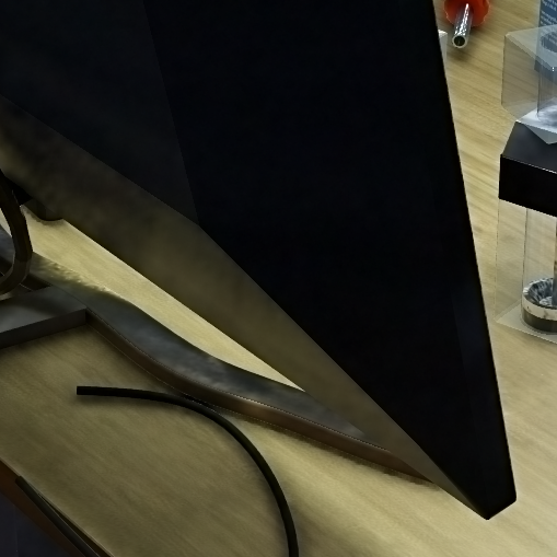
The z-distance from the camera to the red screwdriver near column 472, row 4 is 1486 mm.
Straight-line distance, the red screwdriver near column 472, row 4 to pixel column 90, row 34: 641 mm.
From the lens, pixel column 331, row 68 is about 790 mm away.
